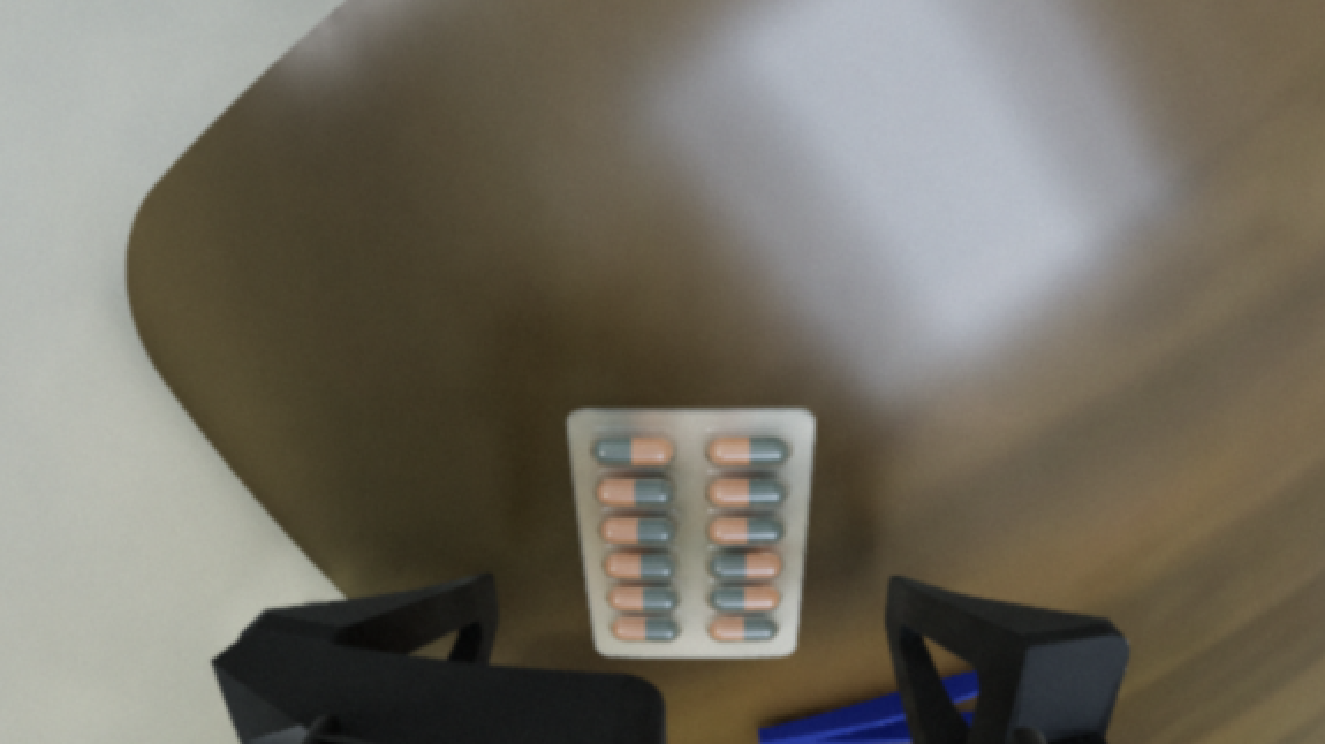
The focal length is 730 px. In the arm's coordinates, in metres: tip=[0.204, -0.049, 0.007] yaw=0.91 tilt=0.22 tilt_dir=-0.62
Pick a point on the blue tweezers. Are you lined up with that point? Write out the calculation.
Blue tweezers: at (844, 731)
Where the gripper would land: (691, 569)
Error right in the picture: about 0.047 m
Error up in the picture: about -0.064 m
Picture right, in the arm's axes = (cos(yaw), sin(yaw)) = (cos(0.91), sin(0.91)) = (0.614, 0.790)
Picture up, in the arm's axes = (-sin(yaw), cos(yaw)) = (-0.790, 0.614)
Move = error right * picture right + error up * picture up = 0.047 * (0.614, 0.790) + (-0.064) * (-0.790, 0.614) = (0.079, -0.002) m
Target = tip + move = (0.204, -0.049) + (0.079, -0.002) = (0.283, -0.051) m
Distance to move = sqrt(0.079^2 + (-0.002)^2) = 0.079 m
Lined up (within 0.02 m)? 0.079 >= 0.02, so no
